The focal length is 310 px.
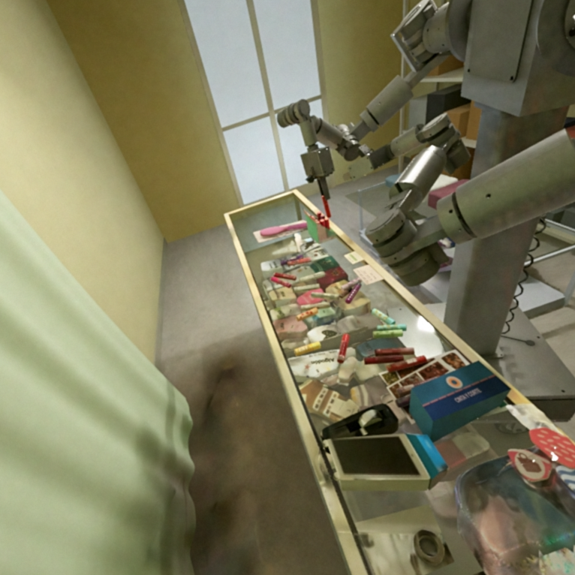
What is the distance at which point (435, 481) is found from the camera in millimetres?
502

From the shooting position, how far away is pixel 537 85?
673 mm

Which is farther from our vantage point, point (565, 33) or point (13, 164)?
point (13, 164)

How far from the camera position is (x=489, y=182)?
1.656 ft

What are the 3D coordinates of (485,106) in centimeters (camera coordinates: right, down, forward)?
(47.5, -44.0, 84.1)

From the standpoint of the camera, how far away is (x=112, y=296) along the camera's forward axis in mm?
1754

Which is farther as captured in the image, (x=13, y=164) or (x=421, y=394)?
(x=13, y=164)

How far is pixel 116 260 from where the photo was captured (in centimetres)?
201.0

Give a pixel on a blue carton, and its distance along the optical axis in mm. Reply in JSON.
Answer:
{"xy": [476, 396], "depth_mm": 560}

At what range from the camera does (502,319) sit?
114.7 cm

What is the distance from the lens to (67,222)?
1.532m

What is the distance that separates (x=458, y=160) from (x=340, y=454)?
0.702m

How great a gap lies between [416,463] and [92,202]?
2271 millimetres

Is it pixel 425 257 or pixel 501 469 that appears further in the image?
pixel 425 257

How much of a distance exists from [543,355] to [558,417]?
0.219m

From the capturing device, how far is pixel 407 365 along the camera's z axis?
0.700m

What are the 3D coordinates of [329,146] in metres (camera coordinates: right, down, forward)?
(0.144, -0.532, 1.225)

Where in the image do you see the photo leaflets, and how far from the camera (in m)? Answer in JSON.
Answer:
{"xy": [456, 363], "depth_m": 0.697}

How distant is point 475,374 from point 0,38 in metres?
2.531
